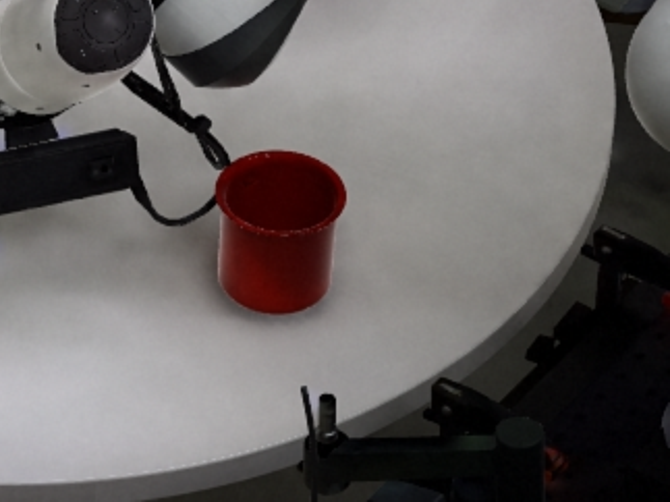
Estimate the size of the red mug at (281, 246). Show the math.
Physical size ≈ 11.7 cm
Endpoints: (281, 149), (281, 314)
Size in pixels = 314 - 149 = 165 px
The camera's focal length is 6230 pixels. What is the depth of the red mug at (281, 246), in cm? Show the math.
Depth = focal length × physical size / size in pixels = 6230 × 11.7 / 165 = 441.8 cm
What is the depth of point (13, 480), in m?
4.254
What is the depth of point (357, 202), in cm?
448.5
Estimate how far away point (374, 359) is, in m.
4.354
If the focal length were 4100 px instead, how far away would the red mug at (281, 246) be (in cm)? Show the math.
Depth = focal length × physical size / size in pixels = 4100 × 11.7 / 165 = 290.7 cm
